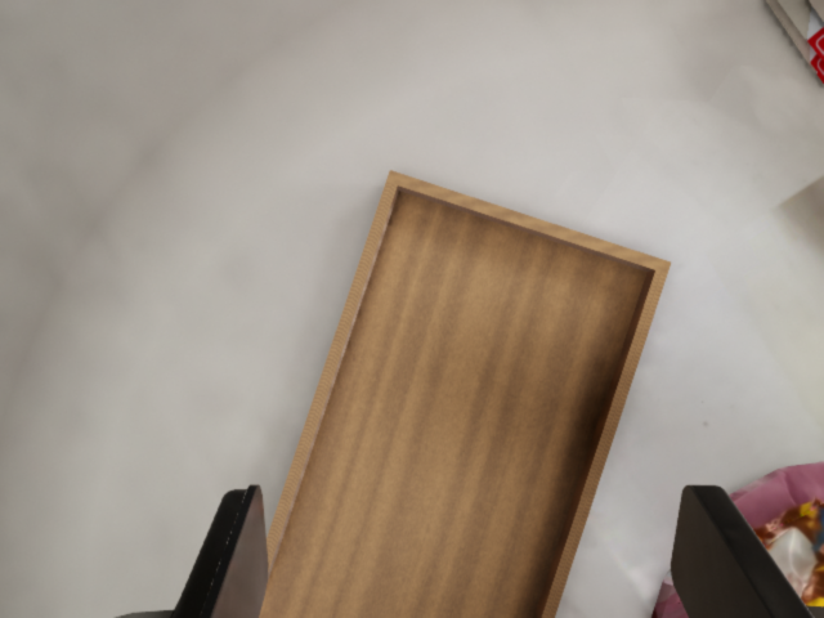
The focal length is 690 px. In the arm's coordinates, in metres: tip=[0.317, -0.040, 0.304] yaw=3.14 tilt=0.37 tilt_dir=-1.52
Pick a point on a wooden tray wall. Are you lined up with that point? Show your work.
Wooden tray wall: at (292, 474)
Going straight down, the gripper lands at: (437, 375)
Error right in the image ≈ -0.094 m
Error up in the image ≈ -0.062 m
Image right, in the arm's axes = (cos(yaw), sin(yaw)) = (cos(3.14), sin(3.14)) = (-1.000, 0.002)
Image up, in the arm's axes = (-sin(yaw), cos(yaw)) = (-0.002, -1.000)
Move = error right · image right + error up · image up = -0.094 · (-1.000, 0.002) + (-0.062) · (-0.002, -1.000) = (0.094, 0.062) m
Goal = tip + move = (0.317, -0.040) + (0.094, 0.062) = (0.411, 0.022) m
Distance to move = √(0.094² + 0.062²) = 0.113 m
Lined up (within 0.02 m)? 0.113 ≥ 0.02, so no
